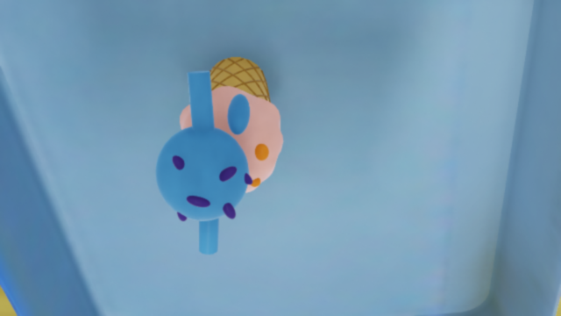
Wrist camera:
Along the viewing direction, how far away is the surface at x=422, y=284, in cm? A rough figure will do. The camera is 26 cm from the surface at x=422, y=284.
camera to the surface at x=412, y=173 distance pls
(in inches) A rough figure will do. It's about 9 in away.
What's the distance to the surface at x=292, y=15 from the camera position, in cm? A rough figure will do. About 18 cm from the camera.
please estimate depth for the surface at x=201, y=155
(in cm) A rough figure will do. About 14 cm.
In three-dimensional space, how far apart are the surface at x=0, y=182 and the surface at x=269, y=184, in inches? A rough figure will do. I get 4 in.
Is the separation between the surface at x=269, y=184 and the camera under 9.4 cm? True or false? false
